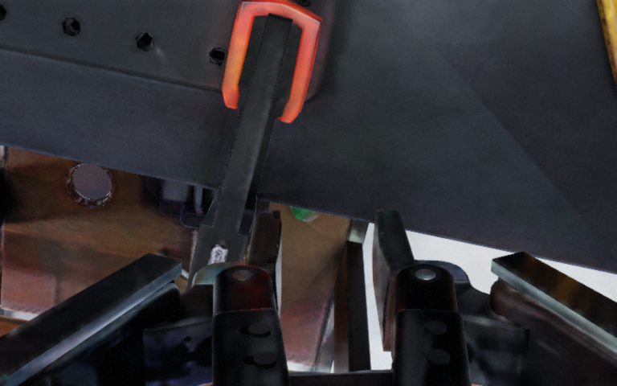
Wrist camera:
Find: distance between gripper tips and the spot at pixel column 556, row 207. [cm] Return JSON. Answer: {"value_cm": 12.0}
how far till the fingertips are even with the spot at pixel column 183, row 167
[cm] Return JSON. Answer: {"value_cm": 8.3}
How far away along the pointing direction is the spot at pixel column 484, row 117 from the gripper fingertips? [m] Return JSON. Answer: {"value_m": 0.079}
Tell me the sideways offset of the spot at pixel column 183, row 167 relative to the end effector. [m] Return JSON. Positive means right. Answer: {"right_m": -0.053}
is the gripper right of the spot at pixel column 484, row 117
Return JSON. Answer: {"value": false}
